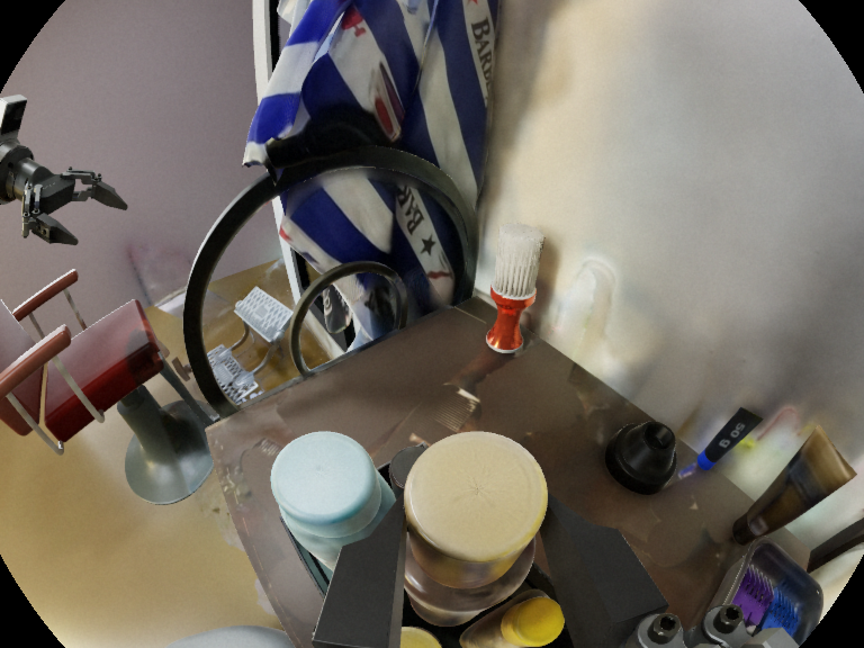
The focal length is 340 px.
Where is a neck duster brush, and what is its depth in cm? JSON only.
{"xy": [521, 287], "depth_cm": 35.5}
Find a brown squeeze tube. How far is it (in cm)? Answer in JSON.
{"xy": [758, 516], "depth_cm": 16.5}
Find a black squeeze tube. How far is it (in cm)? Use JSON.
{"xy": [740, 420], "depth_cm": 21.9}
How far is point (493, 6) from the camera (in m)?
0.24
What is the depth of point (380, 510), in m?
0.13
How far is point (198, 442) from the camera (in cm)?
111.2
